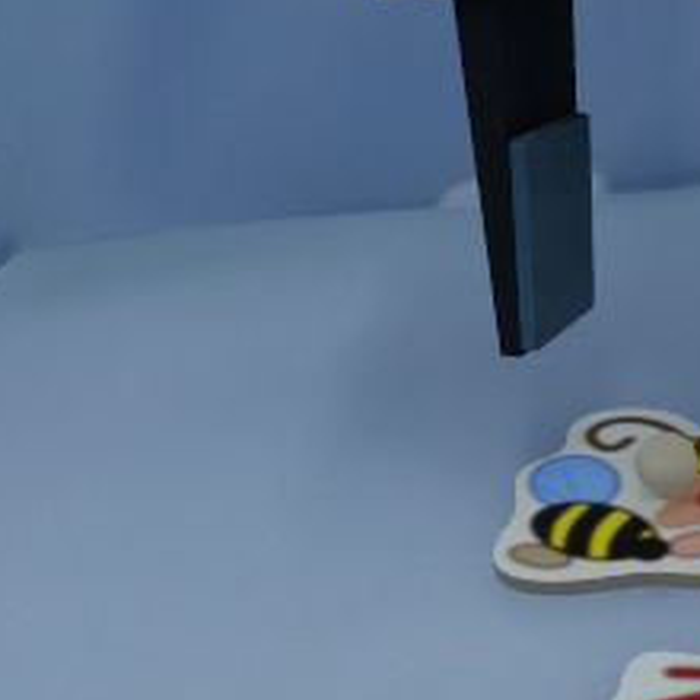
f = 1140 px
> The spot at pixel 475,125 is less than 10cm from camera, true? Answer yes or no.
no
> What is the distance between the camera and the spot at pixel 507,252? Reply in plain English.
Its depth is about 21.0cm.
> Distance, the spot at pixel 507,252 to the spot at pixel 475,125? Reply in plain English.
roughly 2.2cm
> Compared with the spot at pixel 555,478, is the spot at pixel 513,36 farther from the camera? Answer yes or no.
no
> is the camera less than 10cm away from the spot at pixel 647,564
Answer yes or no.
no
